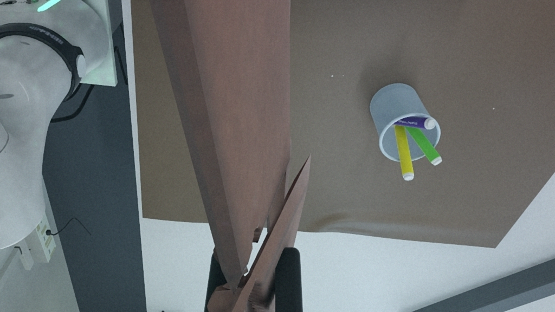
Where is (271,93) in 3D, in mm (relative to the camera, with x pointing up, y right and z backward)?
(13, -1, -87)

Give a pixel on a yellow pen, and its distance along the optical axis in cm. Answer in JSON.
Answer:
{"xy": [404, 163], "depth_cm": 61.6}

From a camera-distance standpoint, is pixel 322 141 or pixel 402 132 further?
pixel 322 141

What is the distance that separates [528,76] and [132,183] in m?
1.544

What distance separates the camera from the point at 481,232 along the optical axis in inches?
35.57

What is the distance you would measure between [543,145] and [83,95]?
143.4 cm

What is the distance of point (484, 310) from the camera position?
1.004 m

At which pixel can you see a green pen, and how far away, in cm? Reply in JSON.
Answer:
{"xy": [417, 131], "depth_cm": 62.2}

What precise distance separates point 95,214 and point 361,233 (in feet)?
4.687

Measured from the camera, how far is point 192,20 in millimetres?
45

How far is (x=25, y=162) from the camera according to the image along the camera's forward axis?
1.531 feet

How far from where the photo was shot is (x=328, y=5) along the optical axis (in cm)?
58.2

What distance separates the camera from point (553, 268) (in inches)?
37.52

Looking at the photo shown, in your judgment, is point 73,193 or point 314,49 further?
point 73,193

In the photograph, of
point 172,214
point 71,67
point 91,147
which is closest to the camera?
point 71,67

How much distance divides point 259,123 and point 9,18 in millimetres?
664

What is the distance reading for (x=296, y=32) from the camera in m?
0.606

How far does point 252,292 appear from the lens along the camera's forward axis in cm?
9.4

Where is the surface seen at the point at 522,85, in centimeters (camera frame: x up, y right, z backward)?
(11.8, 40.9, -67.0)
